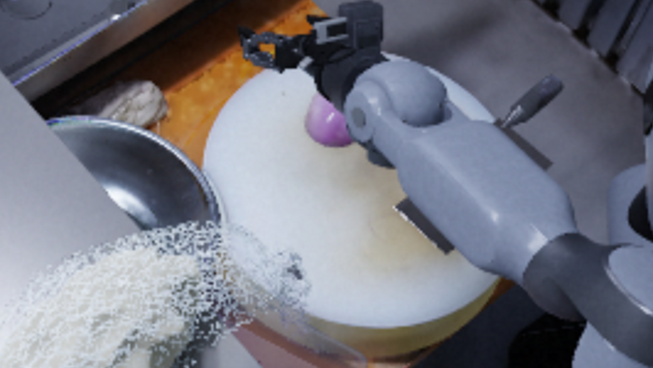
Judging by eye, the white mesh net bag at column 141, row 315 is 1.16 metres from the camera.
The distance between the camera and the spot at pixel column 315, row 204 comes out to 1.75 metres.
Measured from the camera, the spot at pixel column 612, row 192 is 1.88 metres away.
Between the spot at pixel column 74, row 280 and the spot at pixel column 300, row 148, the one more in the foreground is the spot at pixel column 74, row 280.
